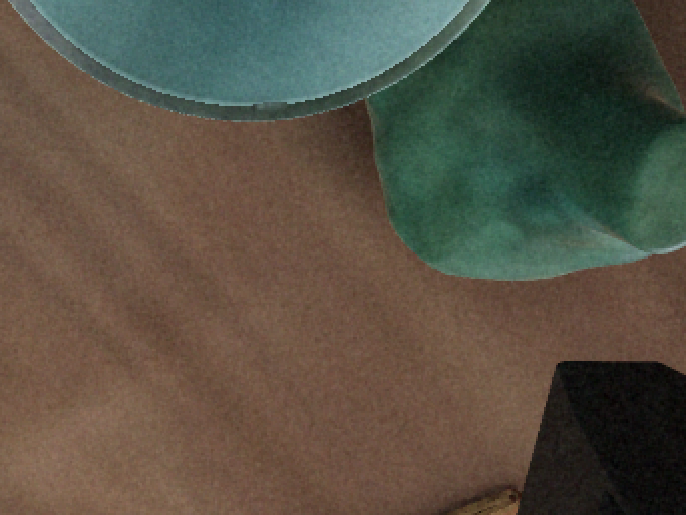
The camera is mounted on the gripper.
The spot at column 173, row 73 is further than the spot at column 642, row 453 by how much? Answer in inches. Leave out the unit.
1.2
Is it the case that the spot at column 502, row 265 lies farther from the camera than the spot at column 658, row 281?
No
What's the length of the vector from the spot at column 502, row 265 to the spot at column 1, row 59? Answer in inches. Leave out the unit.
3.2
